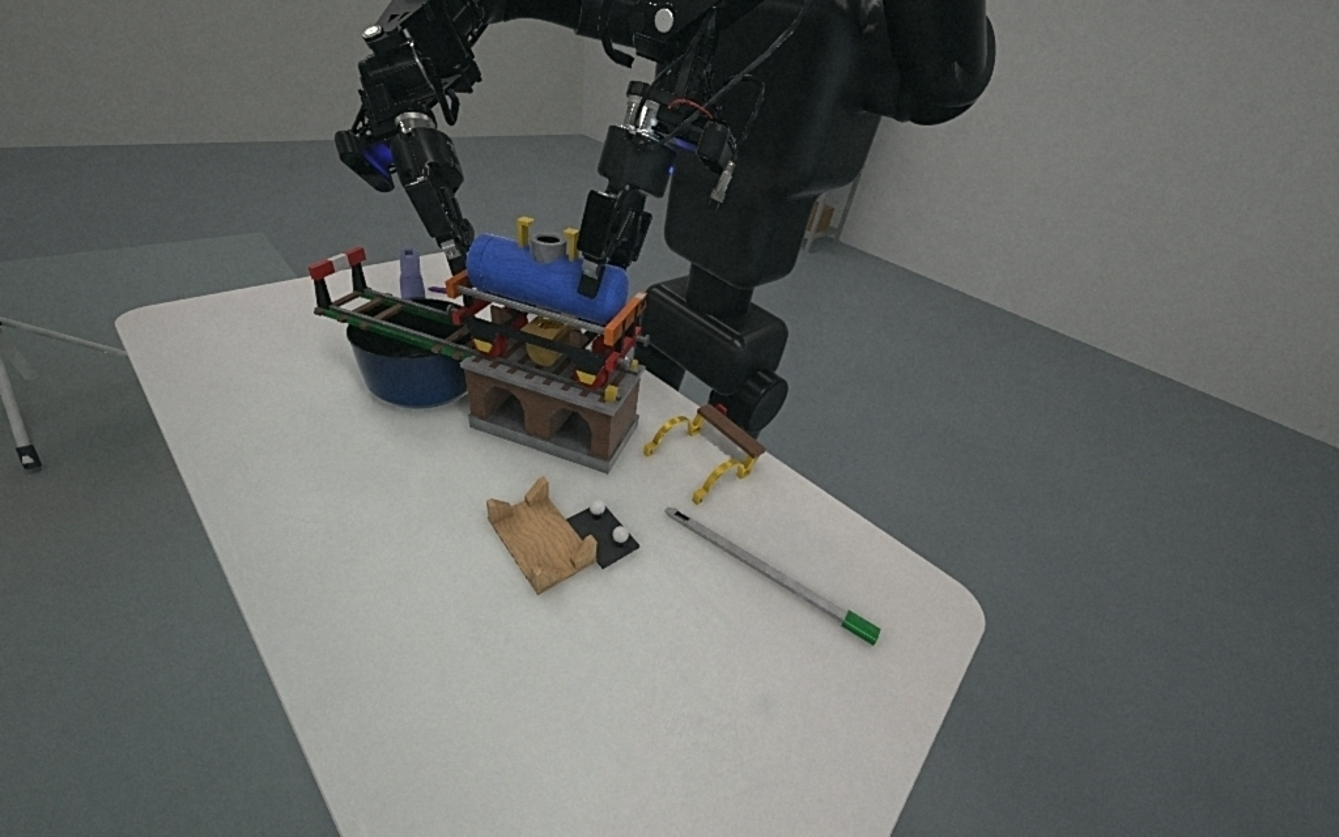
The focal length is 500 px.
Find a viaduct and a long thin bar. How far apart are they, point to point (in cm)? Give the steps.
Viaduct: pixel (562, 420), depth ~ 69.4 cm
Long thin bar: pixel (830, 610), depth ~ 54.6 cm
Difference in the image plane ~ 38.4 cm
Depth difference = 69.4 - 54.6 = 14.8 cm
Distance = sqrt(difference in the image plane**2 + depth difference**2) = sqrt(38.4**2 + 14.8**2) = 41.2 cm
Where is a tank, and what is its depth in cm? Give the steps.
Location: (505, 263)
Edge pixels: (485, 248), (628, 289)
Size in pixels = sqrt((628 - 485)**2 + (289 - 248)**2) = 149 px
Physical size ~ 16.8 cm
Depth = focal length * physical size / size in pixels = 500 * 16.8 / 149 = 56.4 cm
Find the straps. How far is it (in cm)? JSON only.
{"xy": [748, 446], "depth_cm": 68.7}
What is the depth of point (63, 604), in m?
1.147
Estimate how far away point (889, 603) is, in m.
0.574
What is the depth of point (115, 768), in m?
0.941
